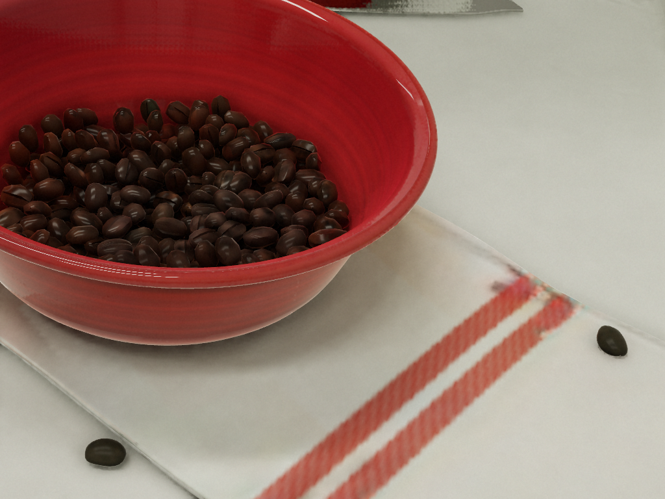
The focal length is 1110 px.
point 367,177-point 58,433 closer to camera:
point 58,433
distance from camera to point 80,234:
34.4 centimeters
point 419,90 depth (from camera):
35.4 centimeters
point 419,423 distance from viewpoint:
31.9 centimeters
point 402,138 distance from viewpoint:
34.7 centimeters
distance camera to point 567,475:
30.4 centimeters
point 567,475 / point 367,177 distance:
11.7 centimeters
